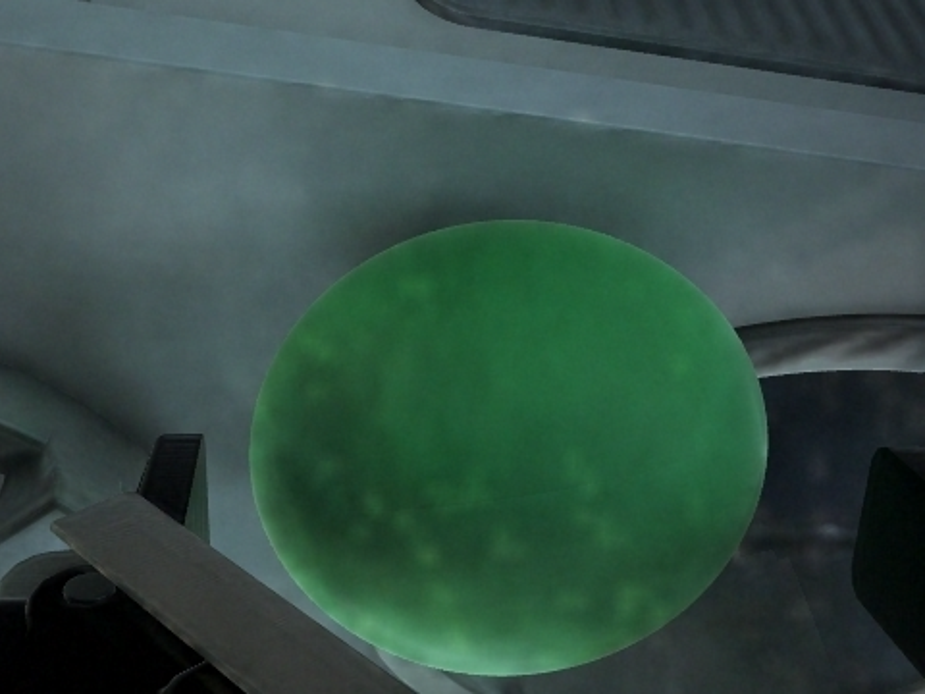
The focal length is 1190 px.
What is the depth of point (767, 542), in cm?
31.9
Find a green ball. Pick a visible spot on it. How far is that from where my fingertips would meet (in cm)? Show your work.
Where the fingertips would meet: at (517, 459), depth: about 17.2 cm
Green ball: at (457, 453), depth: about 13.9 cm
Forward = object depth - fingertip depth = 13.9 - 17.2 = -3.3 cm
Right of the fingertips: about -1.3 cm
Down from the fingertips: about -0.4 cm
Straight-line distance = sqrt(forward^2 + right^2 + down^2) = sqrt((-3.3)^2 + (-1.3)^2 + (-0.4)^2) = 3.6 cm
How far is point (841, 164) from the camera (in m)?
0.171
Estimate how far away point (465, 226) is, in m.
0.162
